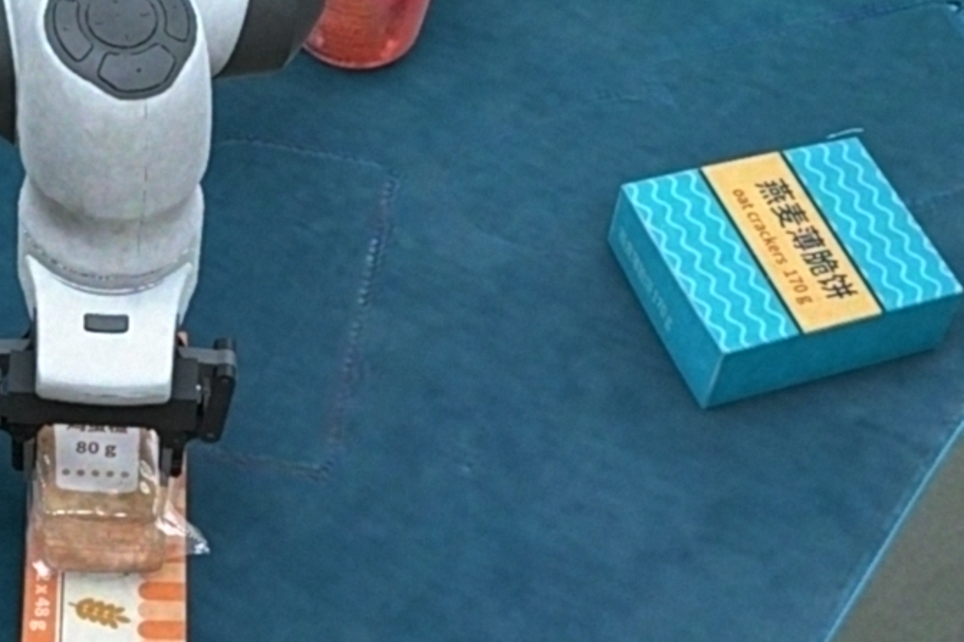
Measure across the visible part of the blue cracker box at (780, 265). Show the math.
Actual size ~ 17.0 cm
Endpoints: (641, 302), (920, 229)
Size in the image = sqrt((920 - 641)**2 + (302 - 229)**2) = 288 px
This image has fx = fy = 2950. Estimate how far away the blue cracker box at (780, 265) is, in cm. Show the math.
Distance from the camera = focal length * actual size / size in the image = 2950 * 17.0 / 288 = 174.1 cm
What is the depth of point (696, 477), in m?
1.685
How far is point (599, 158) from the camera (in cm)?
183.4
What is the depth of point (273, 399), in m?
1.699
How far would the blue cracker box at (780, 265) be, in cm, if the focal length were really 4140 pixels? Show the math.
Distance from the camera = focal length * actual size / size in the image = 4140 * 17.0 / 288 = 244.4 cm
